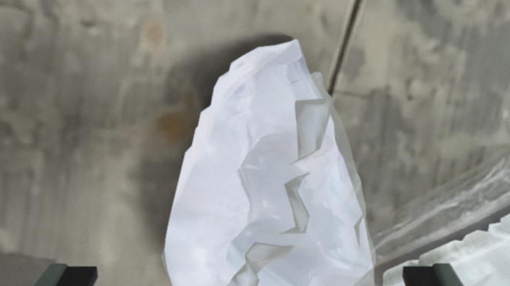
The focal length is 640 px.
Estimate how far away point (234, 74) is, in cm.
30.6
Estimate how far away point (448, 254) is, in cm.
39.3
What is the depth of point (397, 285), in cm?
39.2
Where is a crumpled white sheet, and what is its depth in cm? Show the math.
Pixel: (260, 238)
Edge pixels: (178, 179), (360, 179)
Span in pixels = 360 - 178 = 182 px
Real span ≈ 8.6 cm
Distance from the camera = focal length · real span / span in pixels = 640 · 8.6 / 182 = 30.2 cm
